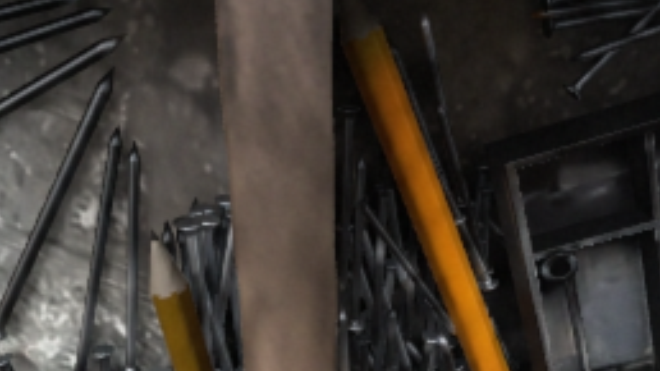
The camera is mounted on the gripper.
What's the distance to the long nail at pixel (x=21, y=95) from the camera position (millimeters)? Roughly 109 mm.
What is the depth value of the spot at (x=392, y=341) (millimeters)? The depth is 126 mm.
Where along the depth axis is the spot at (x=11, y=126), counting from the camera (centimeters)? The camera is 11.5 cm from the spot at (x=11, y=126).
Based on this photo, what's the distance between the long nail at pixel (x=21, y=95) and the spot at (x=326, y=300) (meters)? Somewhere around 0.084 m.
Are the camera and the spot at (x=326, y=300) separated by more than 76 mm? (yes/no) no
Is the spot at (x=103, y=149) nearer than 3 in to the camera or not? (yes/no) no
